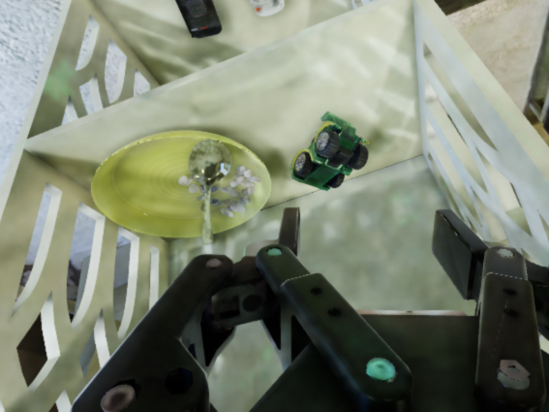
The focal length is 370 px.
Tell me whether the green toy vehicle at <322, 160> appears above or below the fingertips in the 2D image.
In the 2D image, the green toy vehicle at <322, 160> is above the fingertips.
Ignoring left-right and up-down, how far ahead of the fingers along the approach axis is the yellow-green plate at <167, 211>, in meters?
About 0.268 m, forward only.
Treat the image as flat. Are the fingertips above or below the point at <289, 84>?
In the image, the fingertips are below the point at <289, 84>.
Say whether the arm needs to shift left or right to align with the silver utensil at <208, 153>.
From what I can see, left.
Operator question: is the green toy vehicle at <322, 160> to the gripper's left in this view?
Yep
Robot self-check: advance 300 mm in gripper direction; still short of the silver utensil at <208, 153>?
Nope
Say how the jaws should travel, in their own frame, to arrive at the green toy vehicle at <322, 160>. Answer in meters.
You'd move 0.011 m to the left, 0.029 m down and 0.209 m forward.
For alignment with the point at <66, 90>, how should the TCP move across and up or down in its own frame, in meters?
The in-plane displacement from the gripper axis to the point at <66, 90> amounts to 0.300 m to the left and 0.034 m up.
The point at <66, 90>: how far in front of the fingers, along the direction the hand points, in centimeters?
It's 28.4 cm.
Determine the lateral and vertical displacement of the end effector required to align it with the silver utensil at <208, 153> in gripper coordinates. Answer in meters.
The in-plane displacement from the gripper axis to the silver utensil at <208, 153> amounts to 0.129 m to the left and 0.025 m down.
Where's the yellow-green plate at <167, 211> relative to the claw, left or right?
Left, I think.
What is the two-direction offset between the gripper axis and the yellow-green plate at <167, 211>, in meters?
To line the gripper up with the yellow-green plate at <167, 211> in its own frame, it should move 0.199 m to the left and 0.110 m down.
